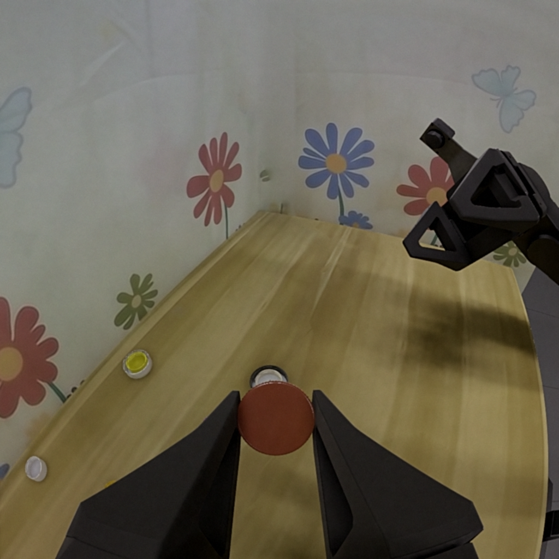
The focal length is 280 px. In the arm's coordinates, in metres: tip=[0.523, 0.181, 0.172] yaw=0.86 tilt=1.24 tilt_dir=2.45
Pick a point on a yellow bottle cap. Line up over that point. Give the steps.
Yellow bottle cap: at (137, 365)
Spot straight below the gripper: (287, 481)
Gap right in the picture ≈ -0.193 m
Gap up in the picture ≈ 0.134 m
Picture right, in the arm's axes = (cos(yaw), sin(yaw)) = (cos(0.86), sin(0.86)) = (0.652, 0.758)
Picture up, in the arm's axes = (-sin(yaw), cos(yaw)) = (-0.758, 0.652)
Move = gap right × picture right + gap up × picture up = -0.193 × (0.652, 0.758) + 0.134 × (-0.758, 0.652) = (-0.227, -0.059) m
Target = tip + move = (0.523, 0.181) + (-0.227, -0.059) = (0.296, 0.122) m
Length of the move = √((-0.227)² + (-0.059)²) = 0.235 m
Lined up before moving (within 0.02 m)? 0.235 ≥ 0.02, so no
